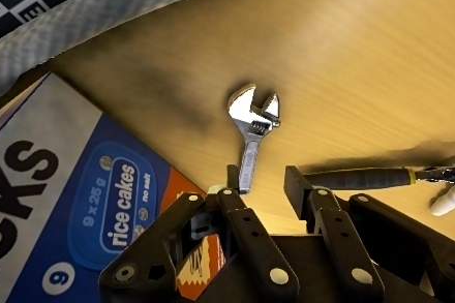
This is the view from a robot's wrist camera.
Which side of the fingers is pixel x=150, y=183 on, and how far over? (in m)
For pixel x=150, y=183: 0.088m to the left.
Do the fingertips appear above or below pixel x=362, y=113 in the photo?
In the photo, the fingertips are below pixel x=362, y=113.
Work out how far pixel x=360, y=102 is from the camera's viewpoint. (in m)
It's about 0.170m away.
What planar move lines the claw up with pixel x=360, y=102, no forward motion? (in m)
0.078m to the right and 0.053m up, roughly.
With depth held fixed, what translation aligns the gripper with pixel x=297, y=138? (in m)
I'd say 0.039m to the right and 0.019m up.
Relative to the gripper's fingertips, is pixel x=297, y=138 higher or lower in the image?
Pixel x=297, y=138 is higher in the image.
